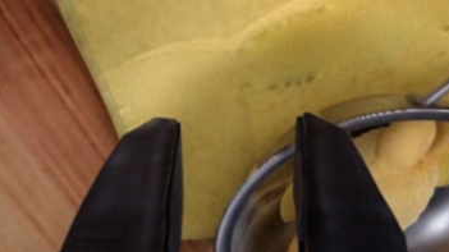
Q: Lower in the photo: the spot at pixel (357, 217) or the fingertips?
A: the spot at pixel (357, 217)
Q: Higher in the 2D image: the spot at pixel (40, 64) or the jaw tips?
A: the spot at pixel (40, 64)
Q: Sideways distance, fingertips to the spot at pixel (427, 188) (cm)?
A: right by 5.3 centimetres
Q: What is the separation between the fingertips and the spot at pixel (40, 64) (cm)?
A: 6.8 centimetres
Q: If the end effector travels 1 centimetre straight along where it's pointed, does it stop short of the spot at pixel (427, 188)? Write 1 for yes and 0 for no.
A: 1
